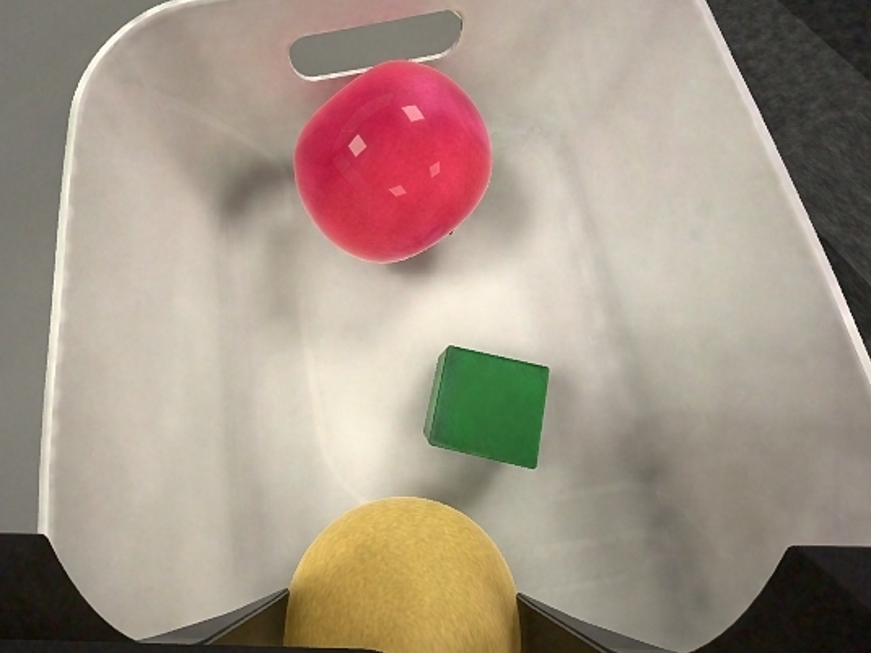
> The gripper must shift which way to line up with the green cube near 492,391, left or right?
right
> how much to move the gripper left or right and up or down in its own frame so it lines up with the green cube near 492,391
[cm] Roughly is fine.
3 cm to the right, then 5 cm up
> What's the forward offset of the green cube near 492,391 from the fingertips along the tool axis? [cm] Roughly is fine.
4 cm
